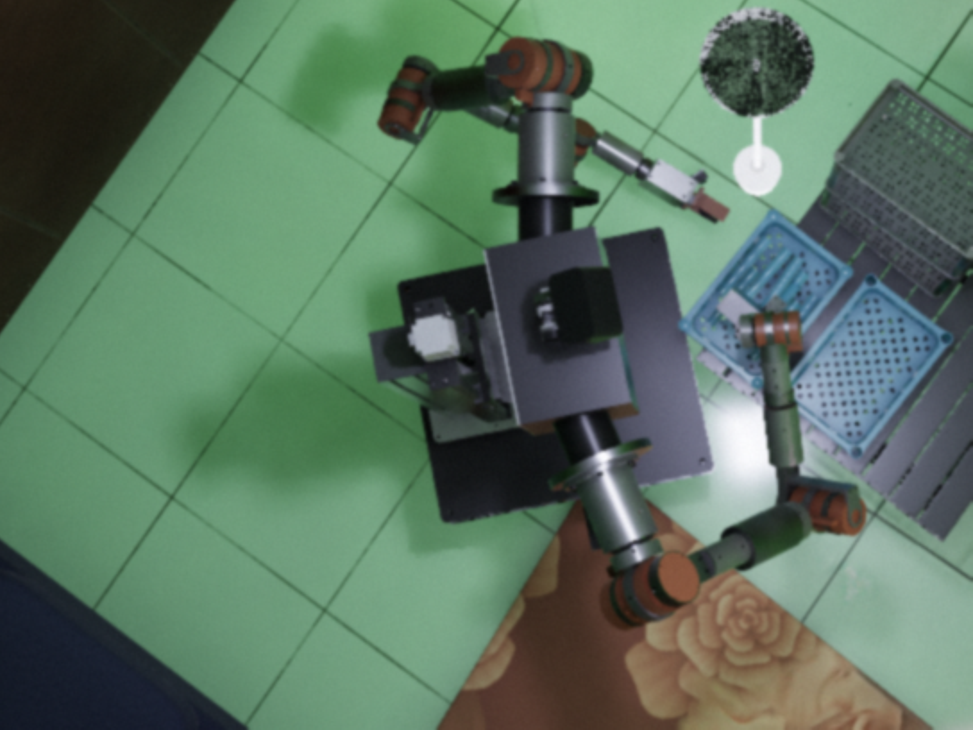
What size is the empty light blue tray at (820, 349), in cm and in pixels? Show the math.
Actual size ≈ 27.5 cm
Opposite edges: (815, 426), (911, 306)
Size in the image = √((911 − 815)² + (426 − 306)²) = 154 px
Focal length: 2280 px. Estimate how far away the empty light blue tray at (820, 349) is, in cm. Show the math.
Depth = focal length × actual size / size in the image = 2280 × 27.5 / 154 = 407.1 cm
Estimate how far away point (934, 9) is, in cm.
470.8
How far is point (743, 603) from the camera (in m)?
4.54
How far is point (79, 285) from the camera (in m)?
4.88
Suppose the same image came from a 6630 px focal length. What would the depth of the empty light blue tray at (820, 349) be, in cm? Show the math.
Depth = focal length × actual size / size in the image = 6630 × 27.5 / 154 = 1183.9 cm
